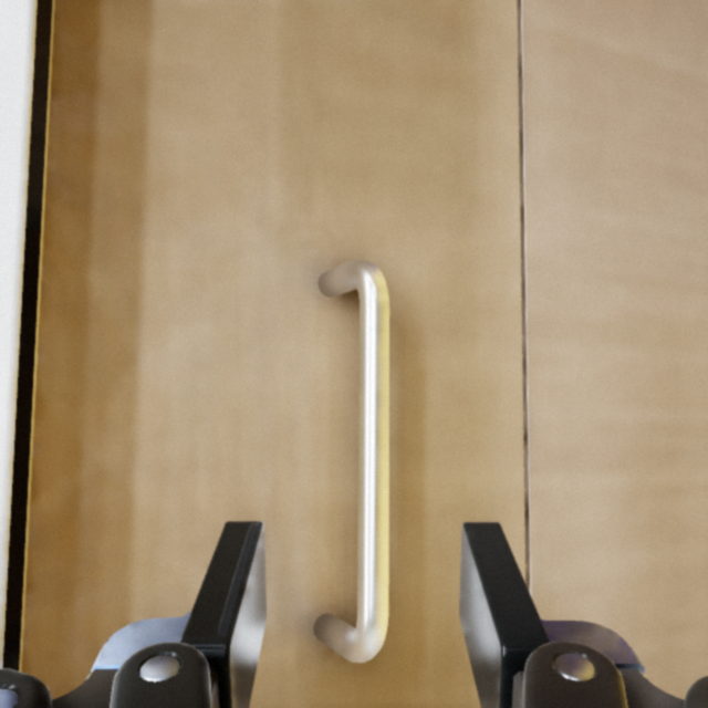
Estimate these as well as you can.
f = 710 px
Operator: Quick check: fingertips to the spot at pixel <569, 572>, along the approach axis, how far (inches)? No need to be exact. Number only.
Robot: 4
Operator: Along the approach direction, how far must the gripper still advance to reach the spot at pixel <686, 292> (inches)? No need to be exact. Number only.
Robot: 6
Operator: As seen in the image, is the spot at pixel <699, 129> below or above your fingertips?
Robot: Above.
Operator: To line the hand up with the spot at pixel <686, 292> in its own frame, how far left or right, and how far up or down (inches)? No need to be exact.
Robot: right: 5 and up: 1
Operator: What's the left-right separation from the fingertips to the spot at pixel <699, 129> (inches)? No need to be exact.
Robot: right: 6
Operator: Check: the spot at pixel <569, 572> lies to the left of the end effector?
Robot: No.
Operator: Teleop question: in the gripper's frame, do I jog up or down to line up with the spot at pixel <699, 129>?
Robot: up
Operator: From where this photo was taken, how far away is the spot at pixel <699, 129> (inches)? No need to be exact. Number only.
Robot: 12
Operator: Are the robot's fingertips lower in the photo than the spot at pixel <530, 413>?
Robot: Yes.
